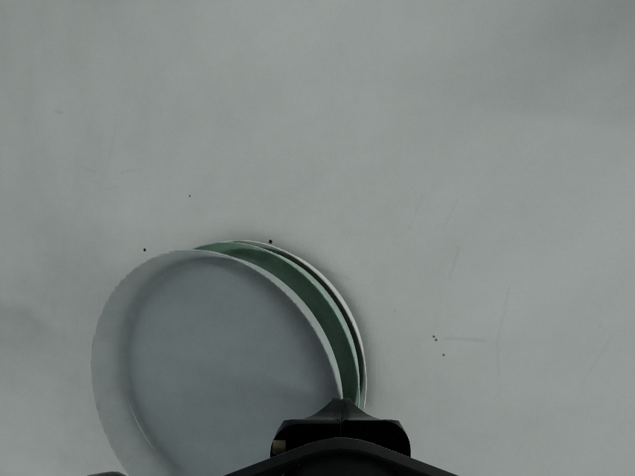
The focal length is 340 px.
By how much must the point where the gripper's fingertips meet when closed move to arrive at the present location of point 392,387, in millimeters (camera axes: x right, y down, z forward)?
(40, 6, 48)

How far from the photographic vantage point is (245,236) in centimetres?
27.1

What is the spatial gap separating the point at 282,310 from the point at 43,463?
15.24 inches

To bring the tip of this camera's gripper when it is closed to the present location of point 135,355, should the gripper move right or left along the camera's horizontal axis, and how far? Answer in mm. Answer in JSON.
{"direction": "left", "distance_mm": 147}

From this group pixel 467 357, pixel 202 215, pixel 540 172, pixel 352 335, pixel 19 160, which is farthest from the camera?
pixel 19 160

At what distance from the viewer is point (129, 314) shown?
0.843 ft

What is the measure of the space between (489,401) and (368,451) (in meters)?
0.151

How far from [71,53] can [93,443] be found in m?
0.377

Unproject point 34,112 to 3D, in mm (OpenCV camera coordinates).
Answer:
(-273, -122, 352)

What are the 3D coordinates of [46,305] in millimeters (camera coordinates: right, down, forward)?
(-276, 69, 370)

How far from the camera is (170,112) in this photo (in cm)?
28.9

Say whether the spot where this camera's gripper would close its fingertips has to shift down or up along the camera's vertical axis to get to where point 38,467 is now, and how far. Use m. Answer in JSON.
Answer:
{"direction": "down", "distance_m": 0.155}

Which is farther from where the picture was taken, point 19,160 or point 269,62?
point 19,160

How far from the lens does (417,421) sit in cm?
23.0

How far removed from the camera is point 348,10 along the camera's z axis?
226 millimetres

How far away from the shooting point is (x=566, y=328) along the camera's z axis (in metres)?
0.191

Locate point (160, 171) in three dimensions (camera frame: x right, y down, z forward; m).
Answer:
(-0.132, -0.056, 0.298)

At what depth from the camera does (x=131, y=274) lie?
0.231 metres

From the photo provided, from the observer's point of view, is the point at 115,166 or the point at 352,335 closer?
the point at 352,335

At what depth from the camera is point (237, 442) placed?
0.765 feet

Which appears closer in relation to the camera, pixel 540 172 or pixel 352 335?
pixel 540 172

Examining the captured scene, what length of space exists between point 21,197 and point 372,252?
0.370 m

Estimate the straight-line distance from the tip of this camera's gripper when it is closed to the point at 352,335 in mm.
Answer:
62

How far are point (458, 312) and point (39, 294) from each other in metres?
0.408

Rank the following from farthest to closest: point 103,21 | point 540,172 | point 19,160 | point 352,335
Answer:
point 19,160 → point 103,21 → point 352,335 → point 540,172

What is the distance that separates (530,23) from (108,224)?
360 mm

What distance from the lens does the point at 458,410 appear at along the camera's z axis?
0.219 meters
